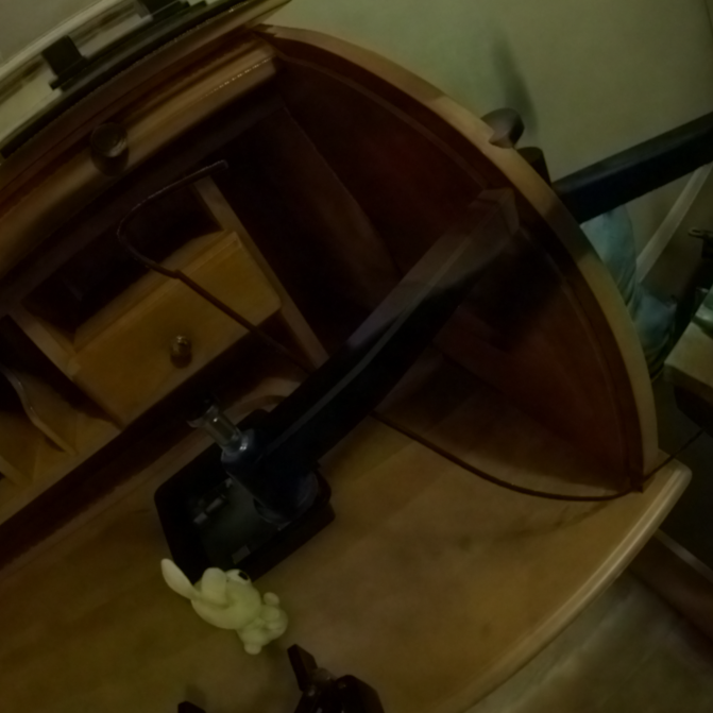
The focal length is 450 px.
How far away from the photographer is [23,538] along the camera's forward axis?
1.805ft

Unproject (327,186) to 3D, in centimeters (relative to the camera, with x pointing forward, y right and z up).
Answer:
(43.0, -2.6, 17.2)

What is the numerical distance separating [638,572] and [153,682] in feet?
1.677

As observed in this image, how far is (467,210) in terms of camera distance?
0.757 feet

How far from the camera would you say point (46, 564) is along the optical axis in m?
0.517

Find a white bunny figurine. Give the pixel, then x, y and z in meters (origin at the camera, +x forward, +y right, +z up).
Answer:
(232, 591), at (0.303, -0.087, -0.182)

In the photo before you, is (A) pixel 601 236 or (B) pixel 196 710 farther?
(A) pixel 601 236

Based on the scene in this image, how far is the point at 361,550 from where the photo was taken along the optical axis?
0.390 meters

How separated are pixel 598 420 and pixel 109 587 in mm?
559

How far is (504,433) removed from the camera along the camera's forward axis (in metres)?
0.416

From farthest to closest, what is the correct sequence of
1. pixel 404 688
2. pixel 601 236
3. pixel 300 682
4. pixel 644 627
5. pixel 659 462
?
pixel 601 236, pixel 644 627, pixel 659 462, pixel 404 688, pixel 300 682

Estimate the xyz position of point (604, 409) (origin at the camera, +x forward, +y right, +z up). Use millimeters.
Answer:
(293, 181, -42)

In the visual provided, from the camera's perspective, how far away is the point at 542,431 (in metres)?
0.397

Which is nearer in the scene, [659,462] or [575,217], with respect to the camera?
[575,217]

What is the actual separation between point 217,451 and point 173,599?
18.4cm

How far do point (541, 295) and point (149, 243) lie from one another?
1.526 ft

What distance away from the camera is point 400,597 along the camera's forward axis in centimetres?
34.3

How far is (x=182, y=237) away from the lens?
0.453 m
